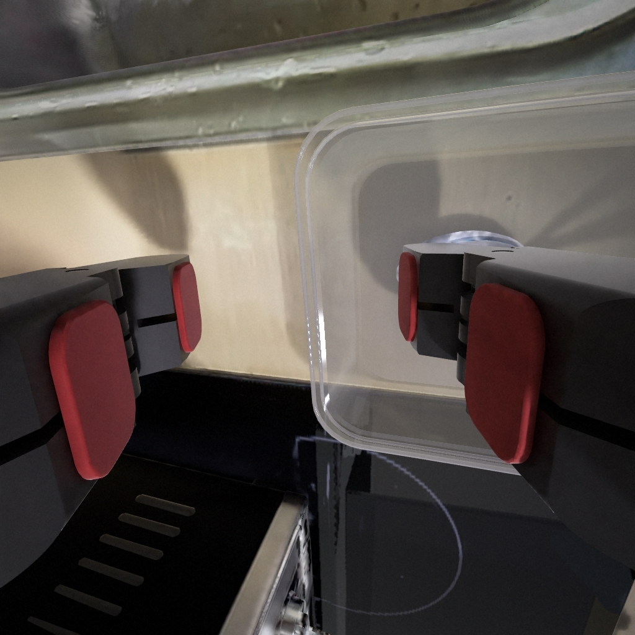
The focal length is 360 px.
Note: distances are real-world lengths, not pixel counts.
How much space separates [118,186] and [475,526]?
1.002 ft

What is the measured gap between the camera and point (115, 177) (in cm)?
21.8

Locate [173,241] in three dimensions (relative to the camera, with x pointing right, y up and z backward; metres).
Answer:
(-0.088, 0.047, -0.222)

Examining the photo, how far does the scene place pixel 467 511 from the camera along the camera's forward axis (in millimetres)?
225

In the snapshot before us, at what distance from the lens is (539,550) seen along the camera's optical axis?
21.9 cm

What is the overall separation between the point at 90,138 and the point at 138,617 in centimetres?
24.9

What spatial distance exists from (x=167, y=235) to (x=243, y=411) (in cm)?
12.6

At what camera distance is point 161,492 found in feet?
0.729

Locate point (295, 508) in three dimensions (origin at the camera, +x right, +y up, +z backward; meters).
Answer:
(-0.013, -0.110, -0.208)

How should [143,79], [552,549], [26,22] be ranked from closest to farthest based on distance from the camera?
[143,79] → [552,549] → [26,22]

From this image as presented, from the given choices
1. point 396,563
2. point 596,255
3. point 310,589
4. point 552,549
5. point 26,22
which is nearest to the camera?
point 596,255

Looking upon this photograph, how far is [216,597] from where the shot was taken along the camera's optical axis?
16.6 cm

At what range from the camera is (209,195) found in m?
0.205

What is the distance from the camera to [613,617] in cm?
22.1

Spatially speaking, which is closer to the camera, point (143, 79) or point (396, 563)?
point (143, 79)

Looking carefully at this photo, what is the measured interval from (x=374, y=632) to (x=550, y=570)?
158mm

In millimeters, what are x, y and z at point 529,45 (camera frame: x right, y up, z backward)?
(83, 106, -140)

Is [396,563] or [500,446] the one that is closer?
[500,446]

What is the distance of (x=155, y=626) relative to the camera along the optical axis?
6.15 inches

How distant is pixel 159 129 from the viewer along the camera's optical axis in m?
0.197

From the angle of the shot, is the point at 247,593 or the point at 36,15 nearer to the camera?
the point at 247,593

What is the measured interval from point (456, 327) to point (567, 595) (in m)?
0.224

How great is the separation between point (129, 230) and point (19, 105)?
10.0cm
